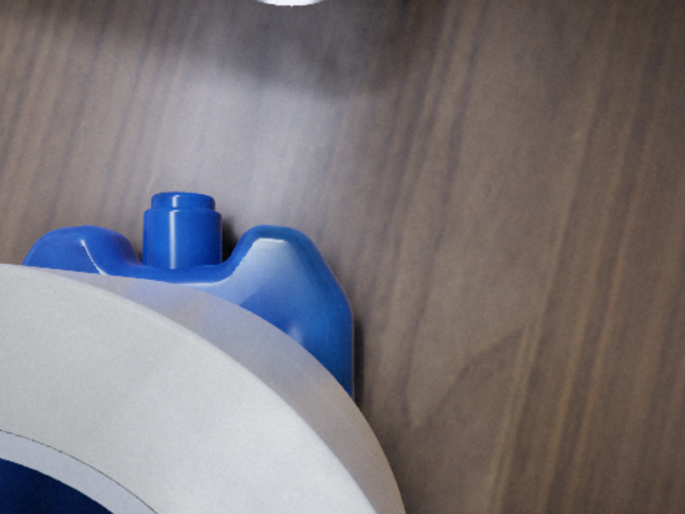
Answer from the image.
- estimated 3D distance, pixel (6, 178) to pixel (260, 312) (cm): 8.9
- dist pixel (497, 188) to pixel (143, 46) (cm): 11.0
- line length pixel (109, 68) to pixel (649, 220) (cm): 16.0
